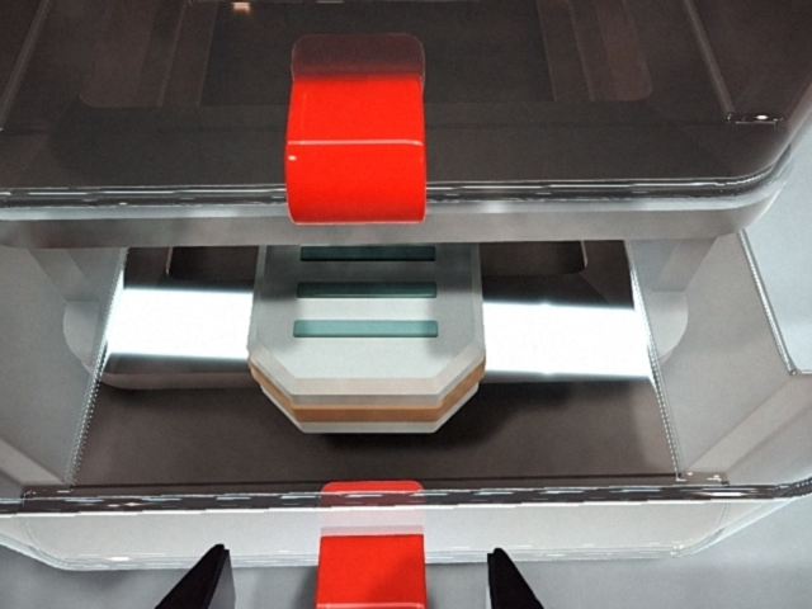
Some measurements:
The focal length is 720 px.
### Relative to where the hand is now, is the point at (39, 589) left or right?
left

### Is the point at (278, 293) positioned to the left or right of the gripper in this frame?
left

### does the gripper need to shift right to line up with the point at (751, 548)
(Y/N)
Y

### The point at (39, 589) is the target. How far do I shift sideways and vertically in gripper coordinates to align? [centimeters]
left by 6.0 cm, down by 2.0 cm

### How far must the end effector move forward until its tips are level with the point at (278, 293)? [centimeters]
3.7 cm

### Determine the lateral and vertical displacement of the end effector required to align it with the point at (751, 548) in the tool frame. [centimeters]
right by 7.2 cm, down by 1.6 cm

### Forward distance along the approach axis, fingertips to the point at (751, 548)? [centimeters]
2.4 cm

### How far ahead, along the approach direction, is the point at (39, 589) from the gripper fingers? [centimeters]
1.6 cm

